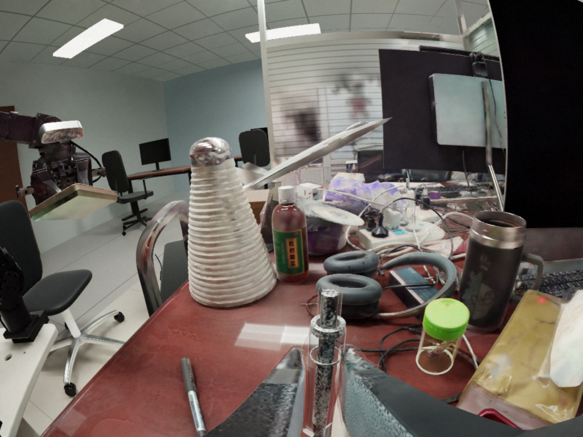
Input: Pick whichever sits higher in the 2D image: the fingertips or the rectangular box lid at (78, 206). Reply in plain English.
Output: The rectangular box lid at (78, 206) is higher in the 2D image.
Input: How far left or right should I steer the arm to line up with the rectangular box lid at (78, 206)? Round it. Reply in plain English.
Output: Looks like 30 cm to the left.
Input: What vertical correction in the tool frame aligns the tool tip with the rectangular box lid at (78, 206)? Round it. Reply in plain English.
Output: 5 cm up.
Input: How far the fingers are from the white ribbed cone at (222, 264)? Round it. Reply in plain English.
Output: That's about 35 cm.
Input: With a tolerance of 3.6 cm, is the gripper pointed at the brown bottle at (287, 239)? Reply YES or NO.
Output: YES
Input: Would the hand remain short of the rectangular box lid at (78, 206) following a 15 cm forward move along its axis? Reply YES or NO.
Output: YES
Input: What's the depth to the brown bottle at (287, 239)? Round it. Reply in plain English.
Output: It's 46 cm away.
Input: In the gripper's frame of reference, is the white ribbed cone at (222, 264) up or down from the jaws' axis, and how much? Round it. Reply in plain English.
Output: Go 5 cm down.
